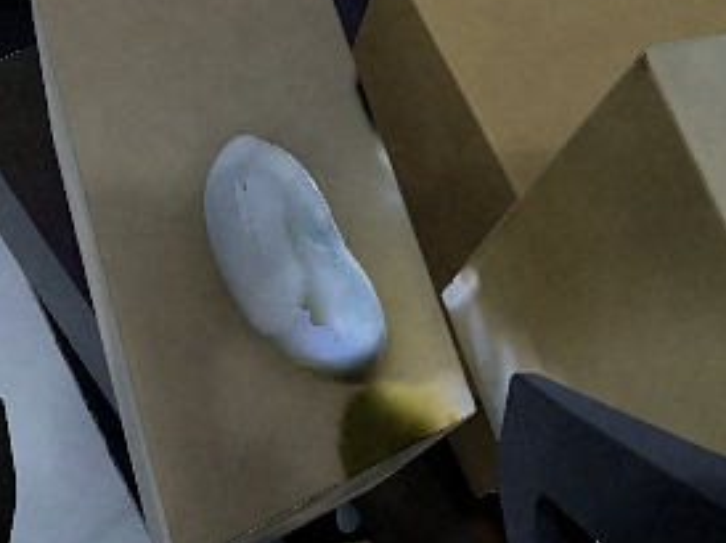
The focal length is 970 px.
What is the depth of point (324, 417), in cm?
21.3
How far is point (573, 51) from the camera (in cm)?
24.2
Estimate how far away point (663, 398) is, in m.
0.145
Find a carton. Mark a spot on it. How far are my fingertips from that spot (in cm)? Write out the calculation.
Where the fingertips would meet: at (256, 430), depth ≈ 11.2 cm
Carton: at (152, 25), depth ≈ 24.0 cm
Ahead = object depth − fingertip depth = 24.0 − 11.2 = 12.8 cm
Right of the fingertips ≈ -2.5 cm
Down from the fingertips ≈ -8.8 cm
Distance = √(ahead² + right² + down²) = √(12.8² + (-2.5)² + (-8.8)²) = 15.7 cm
